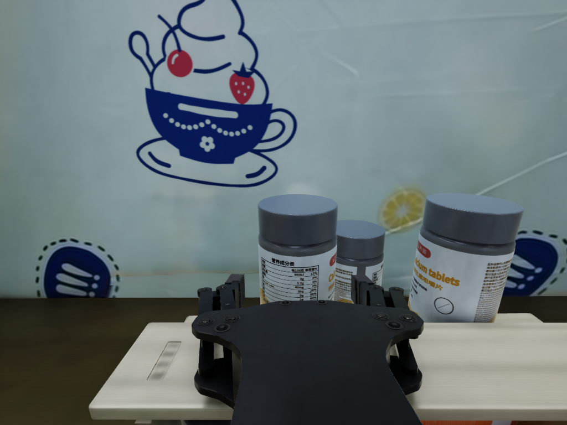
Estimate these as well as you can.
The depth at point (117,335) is 316 mm.
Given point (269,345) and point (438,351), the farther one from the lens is point (438,351).
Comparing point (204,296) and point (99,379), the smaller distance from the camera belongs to point (204,296).
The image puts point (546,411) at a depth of 111 mm.
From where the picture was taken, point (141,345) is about 145 mm away.
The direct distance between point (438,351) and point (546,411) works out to 42 mm.
